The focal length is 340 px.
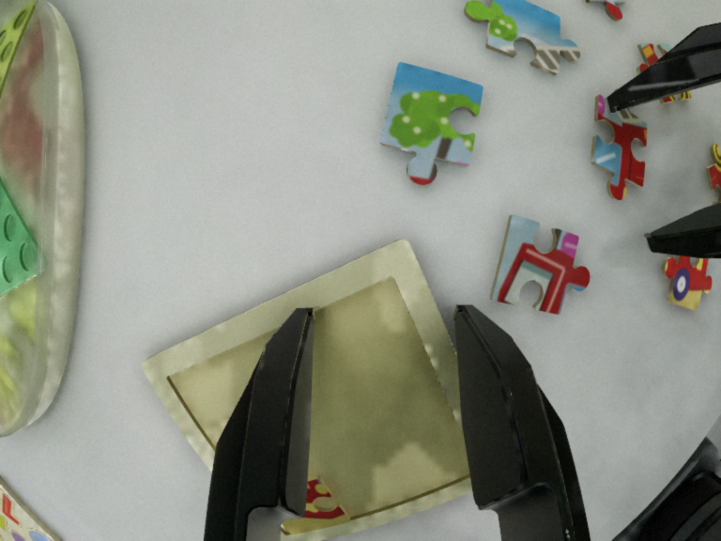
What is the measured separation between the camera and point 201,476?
0.121 meters

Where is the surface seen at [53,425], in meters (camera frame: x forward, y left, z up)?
(0.119, 0.167, -0.084)

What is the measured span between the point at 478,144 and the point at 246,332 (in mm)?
99

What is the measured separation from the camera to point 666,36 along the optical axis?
0.095m

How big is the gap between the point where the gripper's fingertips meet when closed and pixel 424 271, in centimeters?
2.3

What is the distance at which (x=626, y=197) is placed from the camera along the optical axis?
4.23 inches

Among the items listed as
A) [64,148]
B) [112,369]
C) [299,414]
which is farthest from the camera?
[112,369]

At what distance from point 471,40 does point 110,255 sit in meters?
0.156

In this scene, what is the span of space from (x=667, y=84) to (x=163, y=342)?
7.21 inches

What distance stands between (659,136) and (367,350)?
0.158 metres

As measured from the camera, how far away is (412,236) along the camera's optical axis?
109 mm

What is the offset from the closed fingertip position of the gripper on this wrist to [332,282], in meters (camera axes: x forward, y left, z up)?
(0.011, 0.017, 0.007)

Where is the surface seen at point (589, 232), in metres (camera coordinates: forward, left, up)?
(0.109, -0.087, 0.014)

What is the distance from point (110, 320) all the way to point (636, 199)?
22.0cm

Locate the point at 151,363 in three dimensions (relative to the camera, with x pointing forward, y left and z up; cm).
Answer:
(10.8, 7.8, -3.5)

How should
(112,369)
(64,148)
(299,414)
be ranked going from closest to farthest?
(299,414), (64,148), (112,369)

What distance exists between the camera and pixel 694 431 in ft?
0.421

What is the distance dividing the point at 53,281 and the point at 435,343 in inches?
5.65

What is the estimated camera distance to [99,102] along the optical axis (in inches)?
3.87

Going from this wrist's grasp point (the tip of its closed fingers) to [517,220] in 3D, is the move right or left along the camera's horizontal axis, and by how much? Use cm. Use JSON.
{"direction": "right", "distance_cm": 4.4}

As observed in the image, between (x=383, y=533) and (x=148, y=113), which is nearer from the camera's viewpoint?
(x=148, y=113)

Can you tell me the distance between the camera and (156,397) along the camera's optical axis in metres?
0.116

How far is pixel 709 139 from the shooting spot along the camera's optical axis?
0.339ft

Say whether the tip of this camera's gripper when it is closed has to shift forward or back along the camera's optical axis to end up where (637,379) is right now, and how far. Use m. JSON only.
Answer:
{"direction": "forward", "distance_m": 0.025}

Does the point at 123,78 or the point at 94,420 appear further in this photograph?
the point at 94,420

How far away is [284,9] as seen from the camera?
0.315ft
